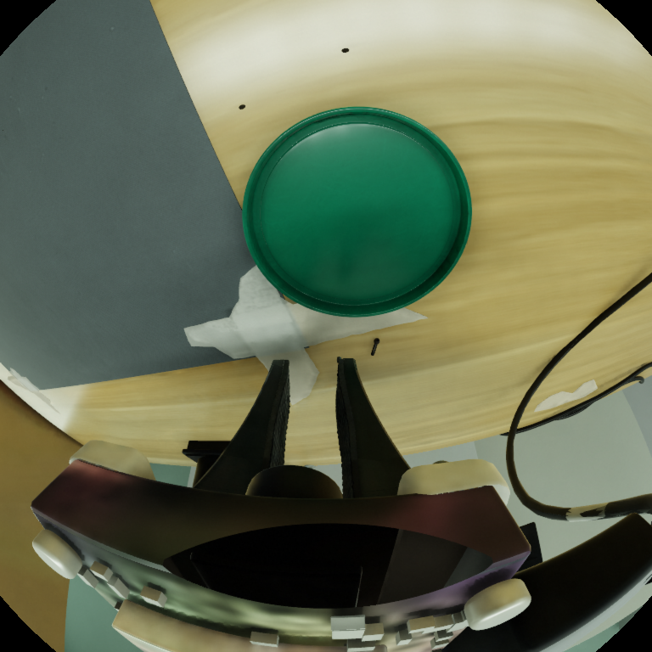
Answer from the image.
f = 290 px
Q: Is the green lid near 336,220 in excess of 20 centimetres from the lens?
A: no
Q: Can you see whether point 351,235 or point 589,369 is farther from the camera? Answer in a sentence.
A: Depth comparison of point 351,235 and point 589,369: the farther is point 589,369.
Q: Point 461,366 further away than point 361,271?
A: yes
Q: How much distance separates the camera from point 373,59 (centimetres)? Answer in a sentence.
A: The distance between the lens and point 373,59 is 6.5 centimetres.
